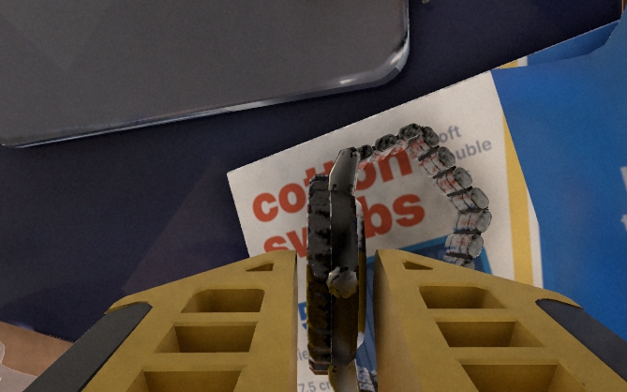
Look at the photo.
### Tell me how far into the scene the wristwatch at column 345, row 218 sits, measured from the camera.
around 8.9 centimeters

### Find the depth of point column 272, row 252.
around 9.2 centimeters

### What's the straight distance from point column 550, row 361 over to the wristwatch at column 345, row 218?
around 4.4 centimeters

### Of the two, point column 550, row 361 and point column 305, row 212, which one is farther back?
point column 305, row 212

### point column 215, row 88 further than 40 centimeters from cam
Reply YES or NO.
NO

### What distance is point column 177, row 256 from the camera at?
around 17.0 centimeters

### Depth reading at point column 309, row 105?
around 15.0 centimeters

